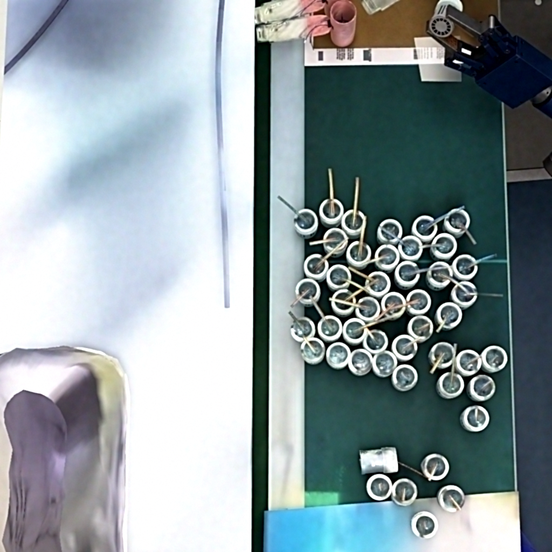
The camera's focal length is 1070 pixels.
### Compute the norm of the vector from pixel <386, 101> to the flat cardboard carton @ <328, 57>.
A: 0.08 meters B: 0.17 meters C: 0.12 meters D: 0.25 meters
C

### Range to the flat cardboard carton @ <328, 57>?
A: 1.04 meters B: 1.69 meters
B

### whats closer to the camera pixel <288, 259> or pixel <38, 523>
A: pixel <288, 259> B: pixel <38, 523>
B

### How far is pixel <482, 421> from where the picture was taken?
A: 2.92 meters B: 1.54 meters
B

